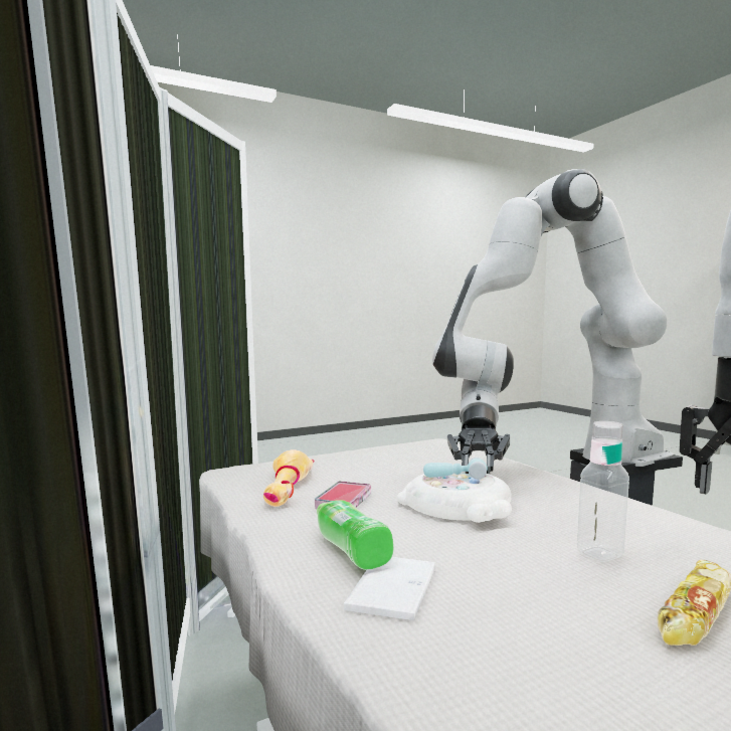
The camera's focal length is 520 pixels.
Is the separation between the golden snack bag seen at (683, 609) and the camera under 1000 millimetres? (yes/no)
yes
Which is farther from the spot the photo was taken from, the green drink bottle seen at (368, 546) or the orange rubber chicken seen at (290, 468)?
orange rubber chicken
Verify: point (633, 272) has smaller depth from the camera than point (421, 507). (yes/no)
no
